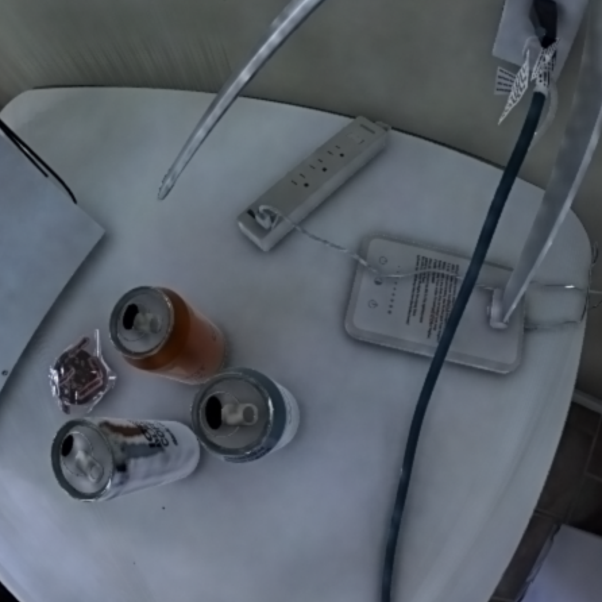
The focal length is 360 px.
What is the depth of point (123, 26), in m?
0.387
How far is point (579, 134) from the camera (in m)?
0.103
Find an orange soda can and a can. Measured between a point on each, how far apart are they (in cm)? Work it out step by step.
Orange soda can: at (142, 320), depth ≈ 25.2 cm
Can: at (243, 400), depth ≈ 22.6 cm
Gap across the image ≈ 9.1 cm
Depth gap = 25.2 − 22.6 = 2.6 cm
Distance = √(gap across the image² + depth gap²) = √(9.1² + 2.6²) = 9.5 cm
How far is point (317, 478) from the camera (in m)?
0.313
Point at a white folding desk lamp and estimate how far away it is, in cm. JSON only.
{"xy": [494, 343], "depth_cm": 30.4}
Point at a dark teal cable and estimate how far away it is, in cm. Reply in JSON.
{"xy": [532, 118], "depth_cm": 17.2}
